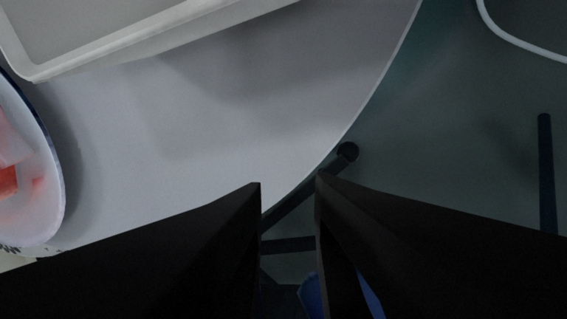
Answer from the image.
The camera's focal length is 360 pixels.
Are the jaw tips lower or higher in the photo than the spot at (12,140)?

lower

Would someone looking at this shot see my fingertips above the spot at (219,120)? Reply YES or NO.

NO

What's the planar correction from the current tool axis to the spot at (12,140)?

left: 6.7 inches; down: 1.2 inches

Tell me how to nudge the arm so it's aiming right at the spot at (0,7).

left: 3.7 inches; up: 1.9 inches

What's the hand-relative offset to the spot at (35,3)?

left: 3.1 inches; up: 1.9 inches; forward: 1.4 inches

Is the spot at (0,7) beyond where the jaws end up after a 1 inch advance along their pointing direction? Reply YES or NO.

YES

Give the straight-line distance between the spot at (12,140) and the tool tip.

8.3 inches

